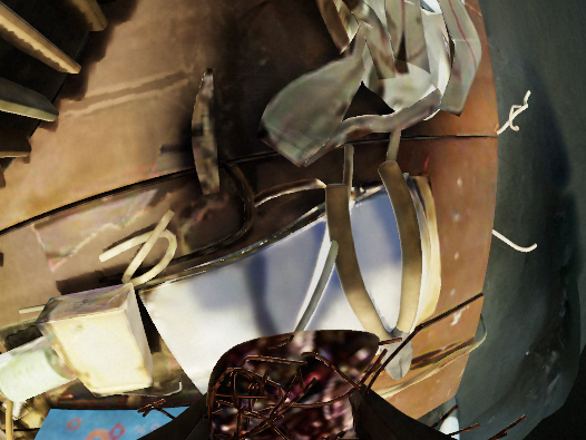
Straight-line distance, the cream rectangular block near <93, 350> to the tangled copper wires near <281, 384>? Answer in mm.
107
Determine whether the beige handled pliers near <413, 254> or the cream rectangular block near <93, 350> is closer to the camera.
cream rectangular block
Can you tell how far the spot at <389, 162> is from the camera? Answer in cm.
16.0
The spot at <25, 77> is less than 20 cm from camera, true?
Yep.
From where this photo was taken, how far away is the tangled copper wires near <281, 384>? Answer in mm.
69
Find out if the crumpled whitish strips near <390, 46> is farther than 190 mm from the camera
Nope.
